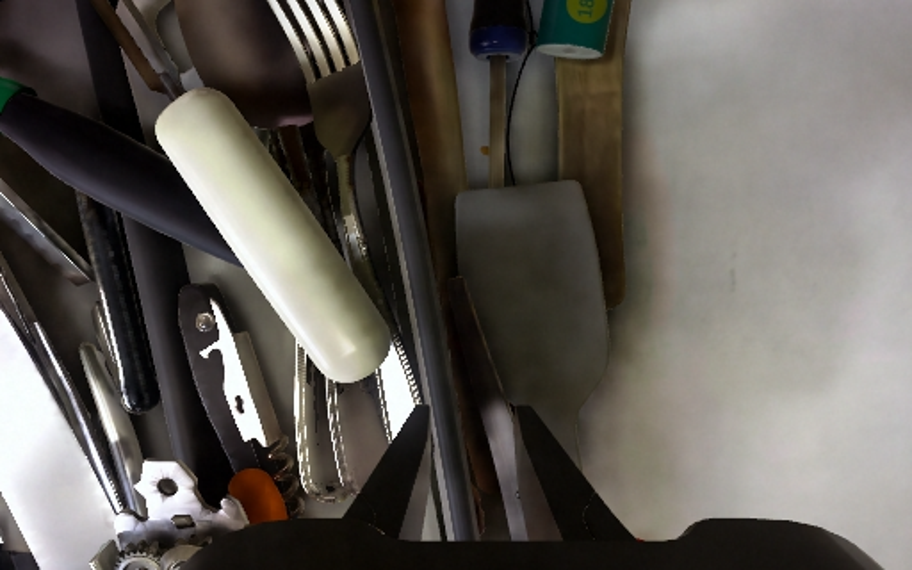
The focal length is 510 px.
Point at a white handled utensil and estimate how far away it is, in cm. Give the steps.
Position in the image: (234, 205)
Edges: (203, 206), (272, 158)
Apparent size = √((272 - 203)² + (206 - 158)²) = 84 px
Actual size ≈ 2.7 cm
Depth = focal length × actual size / apparent size = 510 × 2.7 / 84 = 16.4 cm
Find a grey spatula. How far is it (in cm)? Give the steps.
Position in the image: (553, 284)
Edges: (484, 336), (607, 321)
Apparent size = √((607 - 484)² + (336 - 321)²) = 124 px
Actual size ≈ 4.7 cm
Depth = focal length × actual size / apparent size = 510 × 4.7 / 124 = 19.3 cm
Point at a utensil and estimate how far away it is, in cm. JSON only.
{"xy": [105, 253], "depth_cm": 20.2}
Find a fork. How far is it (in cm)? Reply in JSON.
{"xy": [396, 387], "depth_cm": 19.6}
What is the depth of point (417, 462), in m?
0.115
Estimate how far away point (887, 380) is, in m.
0.204
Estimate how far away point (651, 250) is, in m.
0.207
